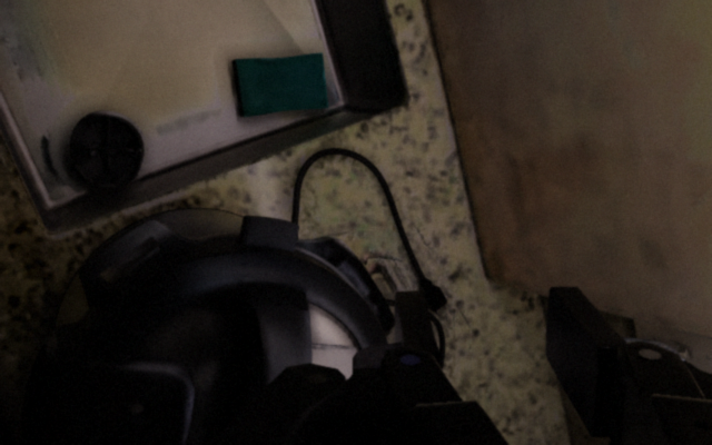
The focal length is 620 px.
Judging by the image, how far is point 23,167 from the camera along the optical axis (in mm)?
654

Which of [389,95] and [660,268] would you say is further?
[389,95]

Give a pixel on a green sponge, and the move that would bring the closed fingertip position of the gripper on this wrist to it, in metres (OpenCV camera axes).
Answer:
[287,85], offset (-0.119, -0.197, 0.590)

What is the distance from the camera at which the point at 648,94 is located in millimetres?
508

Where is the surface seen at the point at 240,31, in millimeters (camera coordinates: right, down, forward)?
(-140, -232, 751)

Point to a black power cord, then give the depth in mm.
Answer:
(435, 302), 726 mm

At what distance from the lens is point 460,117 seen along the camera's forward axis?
2.303 feet

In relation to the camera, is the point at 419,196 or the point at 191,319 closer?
the point at 191,319

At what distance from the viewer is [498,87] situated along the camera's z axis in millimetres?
637

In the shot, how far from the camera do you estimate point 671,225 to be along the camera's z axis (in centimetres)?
53.6

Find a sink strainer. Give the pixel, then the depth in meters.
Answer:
(101, 158), 0.688 meters

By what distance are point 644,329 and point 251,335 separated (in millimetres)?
485

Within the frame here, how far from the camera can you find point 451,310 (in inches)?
30.02

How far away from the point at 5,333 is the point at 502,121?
51.7 cm

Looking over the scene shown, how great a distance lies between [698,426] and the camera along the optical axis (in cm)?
9.6

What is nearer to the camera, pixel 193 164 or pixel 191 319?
pixel 191 319

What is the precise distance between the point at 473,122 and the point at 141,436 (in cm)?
48.1

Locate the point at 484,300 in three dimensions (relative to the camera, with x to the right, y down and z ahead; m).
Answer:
(0.163, 0.099, 0.784)

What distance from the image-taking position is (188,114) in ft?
2.41

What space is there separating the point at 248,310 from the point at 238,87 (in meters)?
0.43
